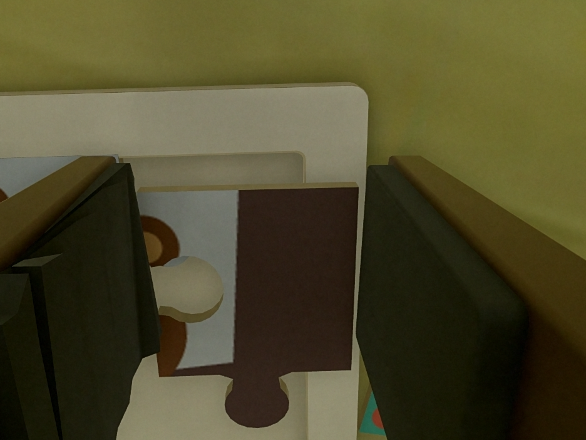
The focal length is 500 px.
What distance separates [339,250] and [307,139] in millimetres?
19

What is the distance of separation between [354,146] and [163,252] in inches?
1.32

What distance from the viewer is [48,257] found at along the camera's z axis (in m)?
0.04

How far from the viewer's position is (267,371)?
2.99 inches

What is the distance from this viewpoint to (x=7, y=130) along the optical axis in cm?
7.6

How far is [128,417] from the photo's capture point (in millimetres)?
99

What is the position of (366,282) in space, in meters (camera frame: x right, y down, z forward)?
(0.009, 0.008, 0.064)

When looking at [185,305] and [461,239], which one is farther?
[185,305]

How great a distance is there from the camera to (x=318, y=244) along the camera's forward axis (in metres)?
0.07

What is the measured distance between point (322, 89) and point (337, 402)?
5.9cm

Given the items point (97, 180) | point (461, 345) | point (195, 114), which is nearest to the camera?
point (461, 345)

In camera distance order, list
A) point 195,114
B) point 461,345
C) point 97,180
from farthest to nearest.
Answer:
point 195,114, point 97,180, point 461,345

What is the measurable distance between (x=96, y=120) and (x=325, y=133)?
35 mm

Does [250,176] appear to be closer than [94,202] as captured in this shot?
No

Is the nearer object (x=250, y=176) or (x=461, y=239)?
(x=461, y=239)

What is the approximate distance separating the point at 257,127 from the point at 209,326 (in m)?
0.03

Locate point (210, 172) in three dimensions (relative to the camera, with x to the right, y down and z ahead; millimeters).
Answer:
(-14, -8, 82)

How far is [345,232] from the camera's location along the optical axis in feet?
0.23

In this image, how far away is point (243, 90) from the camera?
0.247ft

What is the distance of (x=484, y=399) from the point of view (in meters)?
0.03

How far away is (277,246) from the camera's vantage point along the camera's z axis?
2.71 inches

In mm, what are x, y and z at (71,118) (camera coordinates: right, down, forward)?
(-33, -15, 75)

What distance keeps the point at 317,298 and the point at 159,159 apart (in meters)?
0.03
